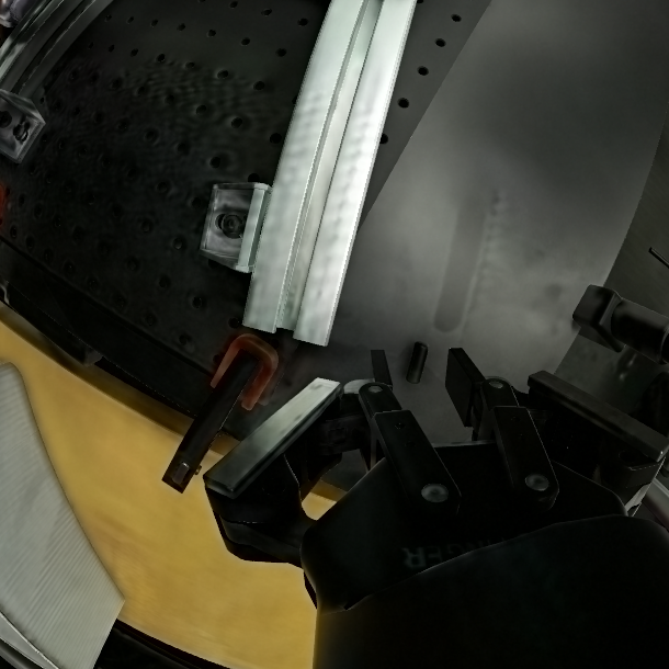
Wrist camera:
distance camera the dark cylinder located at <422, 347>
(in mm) Approximately 194 mm.
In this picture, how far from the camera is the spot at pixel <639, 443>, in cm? That's 7.3 cm.
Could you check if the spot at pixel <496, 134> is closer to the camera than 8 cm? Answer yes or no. no
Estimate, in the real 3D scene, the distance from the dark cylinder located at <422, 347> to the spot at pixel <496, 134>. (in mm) Looks like 137 mm.
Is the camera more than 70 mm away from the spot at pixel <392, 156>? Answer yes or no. yes
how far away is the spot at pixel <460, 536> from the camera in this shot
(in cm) Depth: 6.3 cm.
